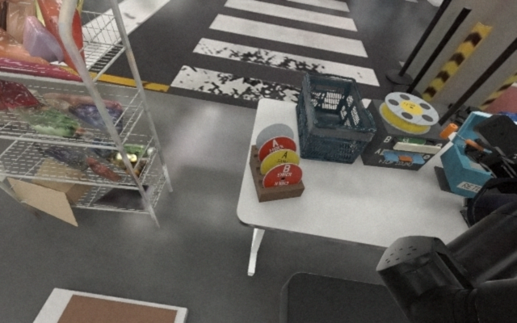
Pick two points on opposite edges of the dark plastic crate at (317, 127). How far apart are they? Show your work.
Actual size ≈ 30.8 cm
Edge pixels: (295, 113), (374, 123)
Apparent size = √((374 - 295)² + (123 - 113)²) = 80 px
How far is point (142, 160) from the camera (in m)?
1.098
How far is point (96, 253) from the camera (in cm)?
122.2
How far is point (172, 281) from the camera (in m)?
1.184
